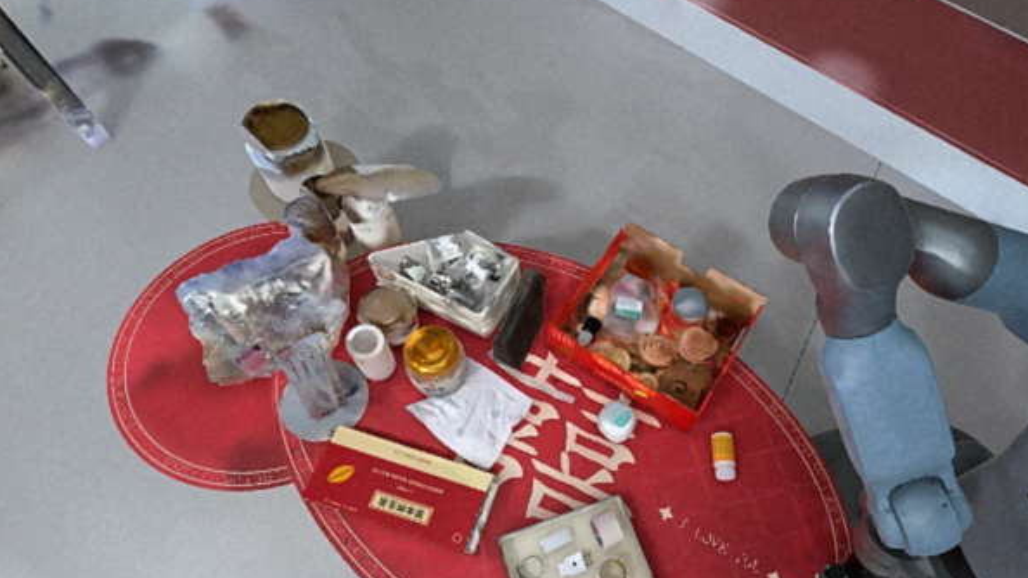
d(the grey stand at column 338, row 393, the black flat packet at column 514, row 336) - 305 mm
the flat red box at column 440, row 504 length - 292 mm
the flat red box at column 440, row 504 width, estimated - 127 mm
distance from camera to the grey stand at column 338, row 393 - 978 mm
